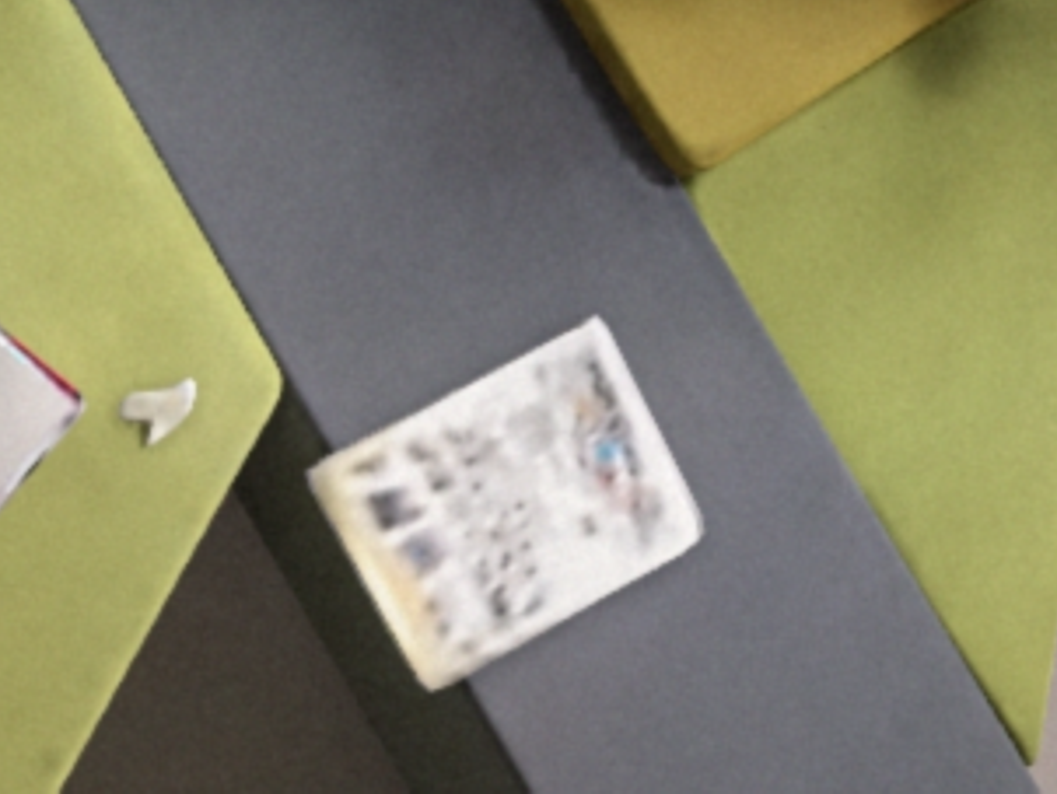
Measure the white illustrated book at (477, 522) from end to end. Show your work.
True span ≈ 34.5 cm
Opposite edges: (363, 583), (657, 426)
Apparent span = √((657 - 363)² + (583 - 426)²) = 333 px
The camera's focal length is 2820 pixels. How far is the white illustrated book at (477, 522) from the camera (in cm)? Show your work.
Distance = focal length · true span / apparent span = 2820 · 34.5 / 333 = 292.2 cm
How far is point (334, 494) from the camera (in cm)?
270.6
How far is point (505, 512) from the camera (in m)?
2.749
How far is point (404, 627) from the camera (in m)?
2.706
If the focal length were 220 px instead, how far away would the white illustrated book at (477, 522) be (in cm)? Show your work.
Distance = focal length · true span / apparent span = 220 · 34.5 / 333 = 22.8 cm
